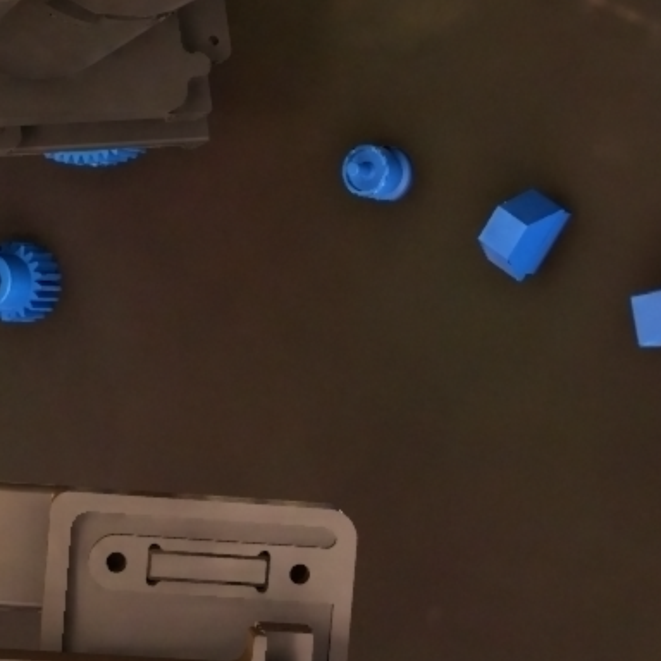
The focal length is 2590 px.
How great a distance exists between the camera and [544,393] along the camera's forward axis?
65.4cm

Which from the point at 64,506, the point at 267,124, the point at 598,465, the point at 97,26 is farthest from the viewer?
the point at 267,124

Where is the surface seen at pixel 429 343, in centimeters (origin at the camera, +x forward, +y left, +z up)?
(66.8, -2.6, -0.3)

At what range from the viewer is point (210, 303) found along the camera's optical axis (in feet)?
2.290

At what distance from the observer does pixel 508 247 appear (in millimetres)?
629

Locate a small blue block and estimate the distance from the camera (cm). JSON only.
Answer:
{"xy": [524, 231], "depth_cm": 62.8}

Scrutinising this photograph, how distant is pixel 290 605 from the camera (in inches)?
16.79

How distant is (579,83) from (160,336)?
137 mm

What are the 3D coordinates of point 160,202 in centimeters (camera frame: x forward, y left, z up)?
(70.5, 4.6, 3.5)

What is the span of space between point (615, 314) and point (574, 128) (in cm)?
4.8

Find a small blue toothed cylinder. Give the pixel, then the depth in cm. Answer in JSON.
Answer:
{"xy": [7, 291], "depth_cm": 70.3}

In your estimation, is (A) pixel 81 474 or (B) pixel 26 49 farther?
(A) pixel 81 474

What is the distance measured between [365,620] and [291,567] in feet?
0.837

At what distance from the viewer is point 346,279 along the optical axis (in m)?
0.679

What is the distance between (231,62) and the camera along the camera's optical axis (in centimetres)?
69.6

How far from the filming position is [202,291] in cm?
69.9

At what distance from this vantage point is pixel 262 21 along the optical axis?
0.692 meters

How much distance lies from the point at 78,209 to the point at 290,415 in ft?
0.285

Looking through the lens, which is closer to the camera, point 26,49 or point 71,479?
point 26,49
